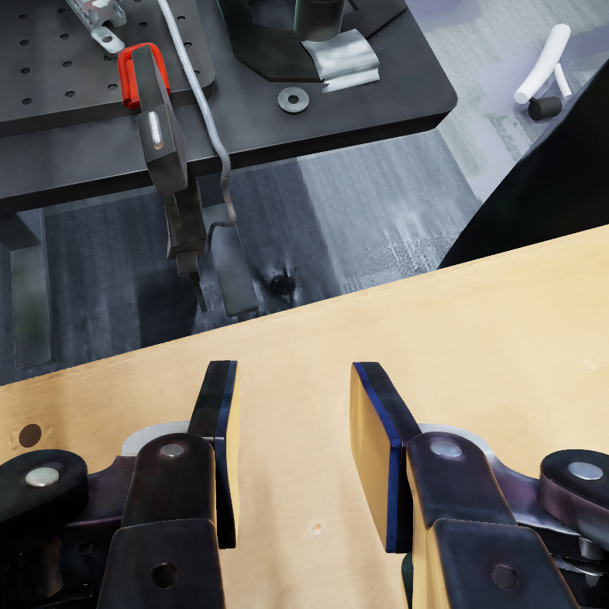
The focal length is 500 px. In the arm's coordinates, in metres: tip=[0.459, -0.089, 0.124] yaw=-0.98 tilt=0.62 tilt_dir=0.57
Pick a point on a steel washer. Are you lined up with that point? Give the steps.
Steel washer: pixel (296, 93)
Spot straight below the gripper: (277, 440)
Error right in the image ≈ 0.014 m
Error up in the image ≈ 0.208 m
Image right, in the arm's axes = (cos(yaw), sin(yaw)) = (cos(-0.98), sin(-0.98)) = (0.557, -0.830)
Image up, in the arm's axes = (-sin(yaw), cos(yaw)) = (0.830, 0.557)
Move = error right * image right + error up * image up = 0.014 * (0.557, -0.830) + 0.208 * (0.830, 0.557) = (0.180, 0.104) m
New position = tip + move = (0.459, -0.089) + (0.180, 0.104) = (0.639, 0.015) m
Length of the move = sqrt(0.180^2 + 0.104^2) = 0.208 m
Lined up (within 0.02 m)? 0.208 >= 0.02, so no
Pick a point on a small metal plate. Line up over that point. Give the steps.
Small metal plate: pixel (101, 32)
Spot straight below the gripper: (277, 440)
Error right in the image ≈ -0.111 m
Error up in the image ≈ 0.243 m
Image right, in the arm's axes = (cos(yaw), sin(yaw)) = (cos(-0.98), sin(-0.98)) = (0.557, -0.830)
Image up, in the arm's axes = (-sin(yaw), cos(yaw)) = (0.830, 0.557)
Move = error right * image right + error up * image up = -0.111 * (0.557, -0.830) + 0.243 * (0.830, 0.557) = (0.140, 0.227) m
New position = tip + move = (0.459, -0.089) + (0.140, 0.227) = (0.599, 0.138) m
Length of the move = sqrt(0.140^2 + 0.227^2) = 0.267 m
Lined up before moving (within 0.02 m)? 0.267 >= 0.02, so no
